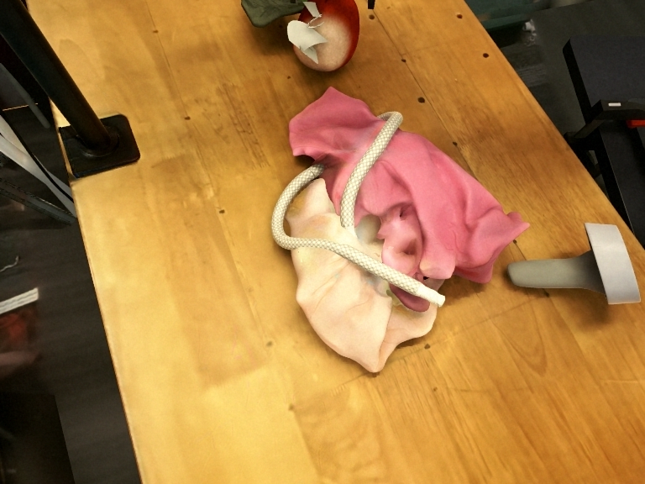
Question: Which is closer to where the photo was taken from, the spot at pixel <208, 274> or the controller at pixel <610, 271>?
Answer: the controller at pixel <610, 271>

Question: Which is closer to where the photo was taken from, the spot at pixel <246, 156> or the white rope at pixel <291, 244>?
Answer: the white rope at pixel <291, 244>

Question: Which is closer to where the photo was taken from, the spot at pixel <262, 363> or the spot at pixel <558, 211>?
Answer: the spot at pixel <262, 363>

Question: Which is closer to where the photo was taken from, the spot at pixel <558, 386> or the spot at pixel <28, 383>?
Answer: the spot at pixel <558, 386>

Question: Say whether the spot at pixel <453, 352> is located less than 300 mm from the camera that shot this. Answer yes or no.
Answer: no

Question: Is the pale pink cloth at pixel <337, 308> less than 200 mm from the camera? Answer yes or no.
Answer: no

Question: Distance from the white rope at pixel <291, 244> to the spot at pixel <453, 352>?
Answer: 202 mm

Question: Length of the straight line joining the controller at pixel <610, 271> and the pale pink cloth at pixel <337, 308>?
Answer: 252 mm

